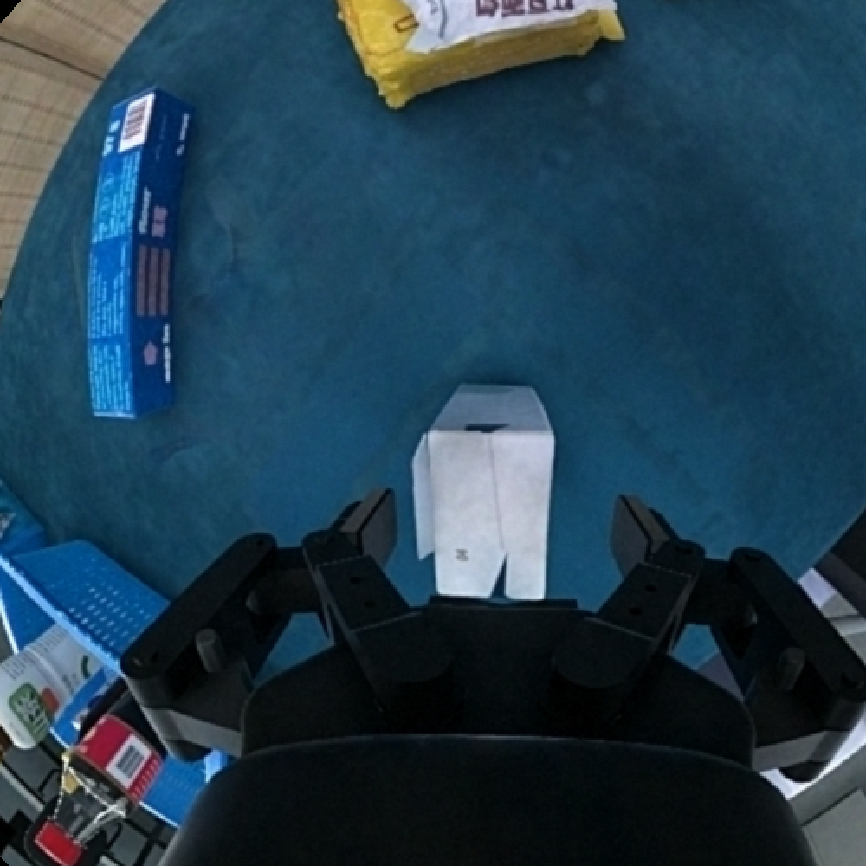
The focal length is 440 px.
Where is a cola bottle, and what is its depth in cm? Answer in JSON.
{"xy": [125, 750], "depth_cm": 18.0}
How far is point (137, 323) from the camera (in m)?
0.20
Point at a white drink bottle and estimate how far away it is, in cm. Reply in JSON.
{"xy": [59, 678], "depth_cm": 19.3}
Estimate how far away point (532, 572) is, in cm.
15.0
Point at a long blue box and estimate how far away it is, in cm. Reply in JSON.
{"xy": [127, 210], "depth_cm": 17.7}
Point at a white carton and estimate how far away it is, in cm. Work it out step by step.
Pixel: (492, 452)
Edges: (414, 486), (550, 494)
Size in the image = √((550 - 414)² + (494 - 486)²) = 136 px
Physical size ≈ 4.4 cm
Depth = focal length · physical size / size in the image = 440 · 4.4 / 136 = 14.2 cm
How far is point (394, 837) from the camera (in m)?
0.02
